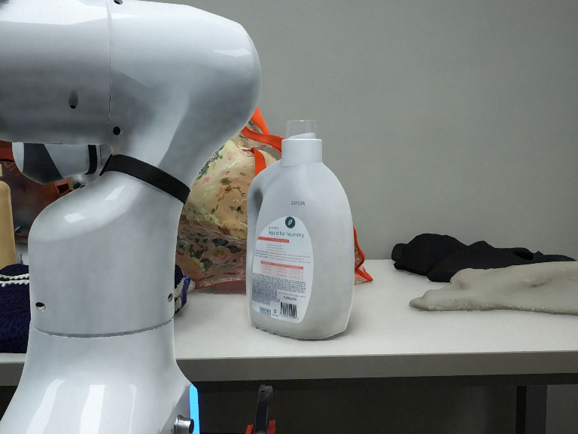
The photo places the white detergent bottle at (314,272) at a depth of 0.82 metres.
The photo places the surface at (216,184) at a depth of 1.05 metres.
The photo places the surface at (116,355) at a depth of 0.44 metres.
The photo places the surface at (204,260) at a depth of 1.12 metres.
